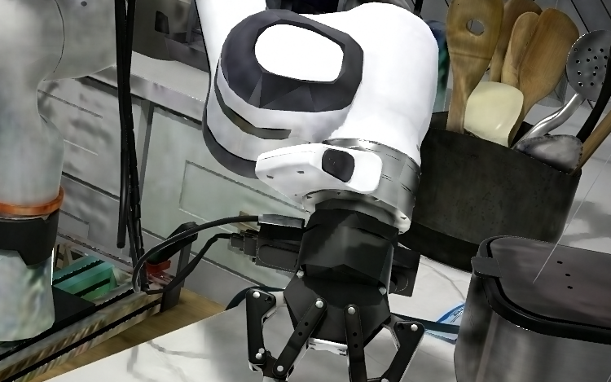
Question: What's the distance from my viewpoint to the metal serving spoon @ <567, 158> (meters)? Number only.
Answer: 1.49

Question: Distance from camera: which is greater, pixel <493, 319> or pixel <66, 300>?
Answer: pixel <66, 300>

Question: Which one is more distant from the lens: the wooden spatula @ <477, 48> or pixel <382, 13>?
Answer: wooden spatula @ <477, 48>

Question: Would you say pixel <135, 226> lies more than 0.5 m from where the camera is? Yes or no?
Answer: yes

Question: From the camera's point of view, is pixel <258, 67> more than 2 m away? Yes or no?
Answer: no

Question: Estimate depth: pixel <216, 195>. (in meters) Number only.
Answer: 2.04

